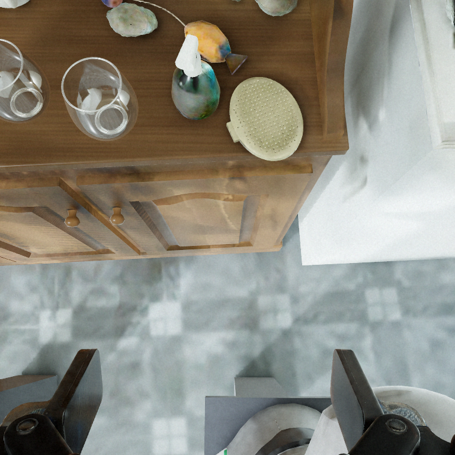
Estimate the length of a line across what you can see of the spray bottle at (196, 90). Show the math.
Physical span ≈ 6.2 cm
Opposite edges: (172, 98), (218, 84)
Span in the image = sqrt((218 - 172)^2 + (98 - 84)^2) = 48 px
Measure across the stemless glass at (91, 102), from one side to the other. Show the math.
Physical span ≈ 8.0 cm
Opposite edges: (69, 114), (130, 83)
Span in the image = sqrt((130 - 69)^2 + (114 - 83)^2) = 68 px
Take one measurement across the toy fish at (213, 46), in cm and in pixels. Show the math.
Physical span ≈ 9.1 cm
Opposite edges: (189, 23), (236, 69)
Span in the image = sqrt((236 - 189)^2 + (69 - 23)^2) = 66 px
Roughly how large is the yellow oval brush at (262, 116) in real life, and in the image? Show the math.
Physical span ≈ 10.5 cm
Opposite edges: (230, 101), (302, 136)
Span in the image = sqrt((302 - 230)^2 + (136 - 101)^2) = 80 px
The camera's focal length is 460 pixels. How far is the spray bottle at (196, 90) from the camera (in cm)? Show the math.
Depth = focal length * physical span / span in the image = 460 * 6.2 / 48 = 59.4 cm
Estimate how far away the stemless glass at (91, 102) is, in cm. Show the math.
Depth = focal length * physical span / span in the image = 460 * 8.0 / 68 = 54.1 cm
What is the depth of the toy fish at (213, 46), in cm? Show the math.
Depth = focal length * physical span / span in the image = 460 * 9.1 / 66 = 63.4 cm
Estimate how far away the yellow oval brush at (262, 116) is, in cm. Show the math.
Depth = focal length * physical span / span in the image = 460 * 10.5 / 80 = 60.4 cm
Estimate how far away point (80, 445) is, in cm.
14.4
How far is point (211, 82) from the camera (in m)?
0.560
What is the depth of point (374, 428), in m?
0.122
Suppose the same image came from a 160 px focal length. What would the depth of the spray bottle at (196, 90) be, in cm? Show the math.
Depth = focal length * physical span / span in the image = 160 * 6.2 / 48 = 20.7 cm
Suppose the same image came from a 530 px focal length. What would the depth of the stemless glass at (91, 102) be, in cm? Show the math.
Depth = focal length * physical span / span in the image = 530 * 8.0 / 68 = 62.4 cm
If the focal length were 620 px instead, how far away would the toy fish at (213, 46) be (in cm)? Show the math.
Depth = focal length * physical span / span in the image = 620 * 9.1 / 66 = 85.5 cm
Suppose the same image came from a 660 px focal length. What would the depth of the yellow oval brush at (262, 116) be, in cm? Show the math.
Depth = focal length * physical span / span in the image = 660 * 10.5 / 80 = 86.6 cm
